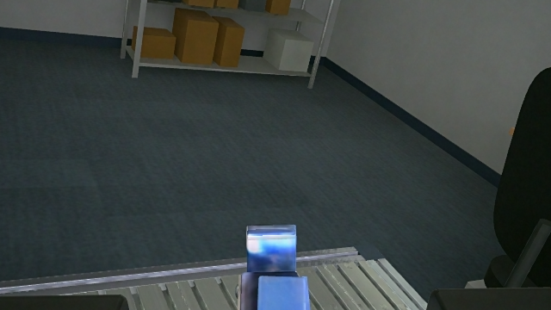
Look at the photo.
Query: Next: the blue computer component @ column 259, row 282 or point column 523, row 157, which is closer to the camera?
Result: The blue computer component @ column 259, row 282
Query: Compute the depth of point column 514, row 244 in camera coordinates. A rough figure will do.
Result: About 157 centimeters
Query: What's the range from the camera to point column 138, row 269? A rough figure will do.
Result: About 78 centimeters
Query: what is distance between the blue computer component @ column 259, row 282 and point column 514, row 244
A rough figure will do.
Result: About 156 centimeters
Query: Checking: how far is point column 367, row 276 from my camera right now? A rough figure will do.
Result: About 90 centimeters
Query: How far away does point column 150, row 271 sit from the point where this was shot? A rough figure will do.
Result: About 78 centimeters
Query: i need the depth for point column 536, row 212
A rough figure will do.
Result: About 148 centimeters
